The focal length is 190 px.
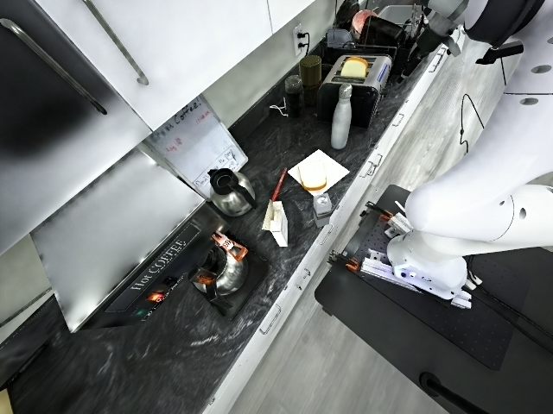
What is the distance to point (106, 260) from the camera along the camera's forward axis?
0.847 feet

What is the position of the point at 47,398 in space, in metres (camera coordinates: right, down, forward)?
(-0.711, 0.595, 0.584)

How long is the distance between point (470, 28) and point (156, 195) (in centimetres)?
56.3

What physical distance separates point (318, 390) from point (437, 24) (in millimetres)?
1772

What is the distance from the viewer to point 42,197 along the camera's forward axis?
0.951 ft

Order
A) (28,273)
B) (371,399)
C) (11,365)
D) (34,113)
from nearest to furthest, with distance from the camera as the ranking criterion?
(34,113), (28,273), (11,365), (371,399)

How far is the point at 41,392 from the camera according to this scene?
596 mm

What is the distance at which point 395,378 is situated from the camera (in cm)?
107.8

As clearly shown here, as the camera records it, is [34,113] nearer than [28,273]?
Yes

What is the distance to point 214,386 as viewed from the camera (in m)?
0.522

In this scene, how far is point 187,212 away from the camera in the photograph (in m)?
0.273

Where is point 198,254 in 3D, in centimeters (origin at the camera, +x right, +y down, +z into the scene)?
(-13.9, 8.4, 33.4)

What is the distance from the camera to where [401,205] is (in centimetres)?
79.0

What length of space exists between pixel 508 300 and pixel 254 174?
0.968m

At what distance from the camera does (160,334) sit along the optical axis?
613 millimetres

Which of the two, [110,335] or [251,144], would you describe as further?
[251,144]

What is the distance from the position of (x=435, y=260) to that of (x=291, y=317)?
3.578 feet
